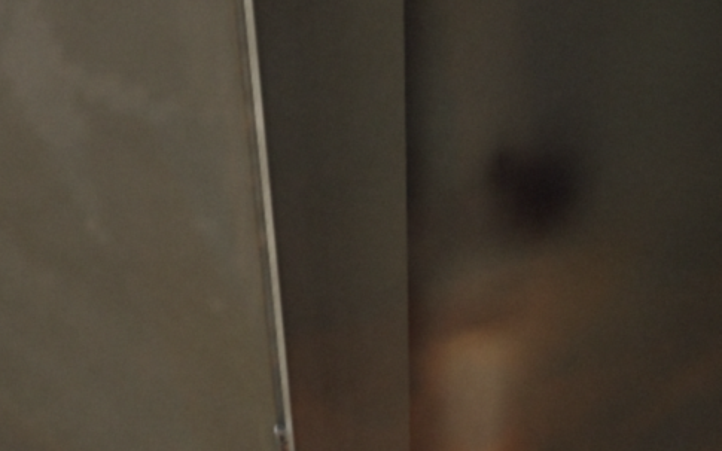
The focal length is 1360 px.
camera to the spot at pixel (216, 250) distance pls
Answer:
I'd say 1020 mm.
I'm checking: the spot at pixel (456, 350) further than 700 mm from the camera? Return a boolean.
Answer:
true
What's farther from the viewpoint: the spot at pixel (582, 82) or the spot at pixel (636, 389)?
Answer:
Looks like the spot at pixel (636, 389).
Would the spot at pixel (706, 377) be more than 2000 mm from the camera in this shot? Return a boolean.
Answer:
false
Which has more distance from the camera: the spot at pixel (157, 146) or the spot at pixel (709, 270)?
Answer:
The spot at pixel (709, 270), it's more distant.
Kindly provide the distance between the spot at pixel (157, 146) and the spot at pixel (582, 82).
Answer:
About 311 mm.
